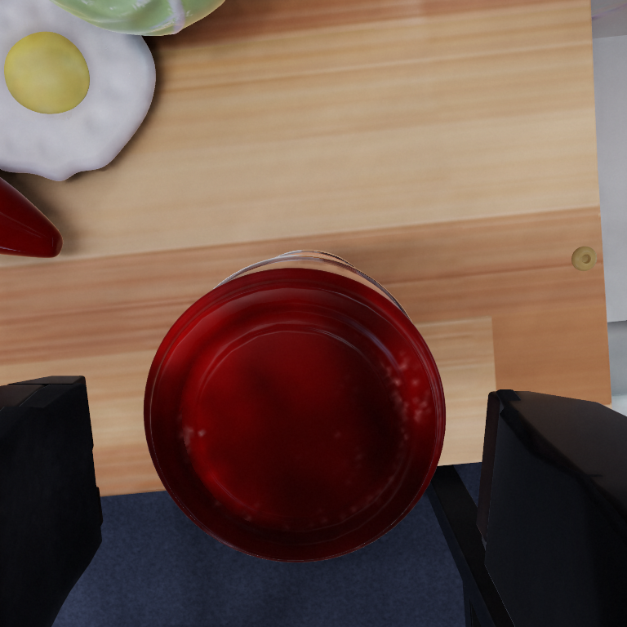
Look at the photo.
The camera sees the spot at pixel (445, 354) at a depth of 7.2 inches.
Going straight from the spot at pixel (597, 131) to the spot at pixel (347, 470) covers 11.5 inches.
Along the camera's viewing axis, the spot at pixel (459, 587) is 30.0 inches out.
